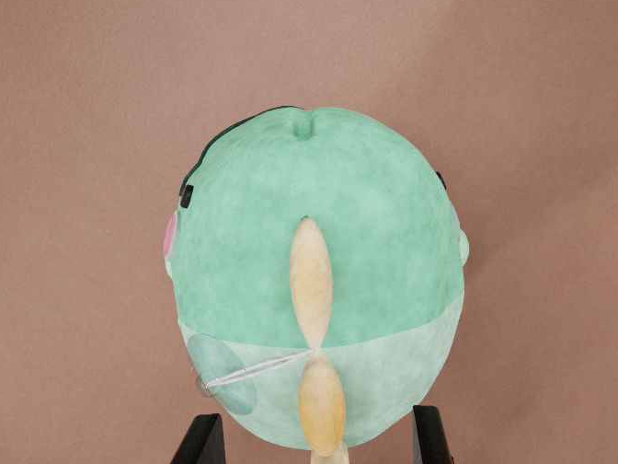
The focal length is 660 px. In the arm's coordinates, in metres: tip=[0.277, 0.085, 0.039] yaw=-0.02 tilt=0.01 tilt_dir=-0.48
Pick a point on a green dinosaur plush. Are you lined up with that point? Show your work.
Green dinosaur plush: at (291, 250)
Going straight down, the gripper lands at: (322, 406)
Error right in the picture: about -0.007 m
Error up in the picture: about 0.044 m
Picture right, in the arm's axes = (cos(yaw), sin(yaw)) = (cos(-0.02), sin(-0.02)) = (1.000, -0.020)
Picture up, in the arm's axes = (-sin(yaw), cos(yaw)) = (0.020, 1.000)
Move = error right * picture right + error up * picture up = -0.007 * (1.000, -0.020) + 0.044 * (0.020, 1.000) = (-0.006, 0.044) m
New position = tip + move = (0.277, 0.085) + (-0.006, 0.044) = (0.271, 0.129) m
Length of the move = sqrt((-0.006)^2 + 0.044^2) = 0.044 m
Lined up (within 0.02 m)? 0.044 >= 0.02, so no
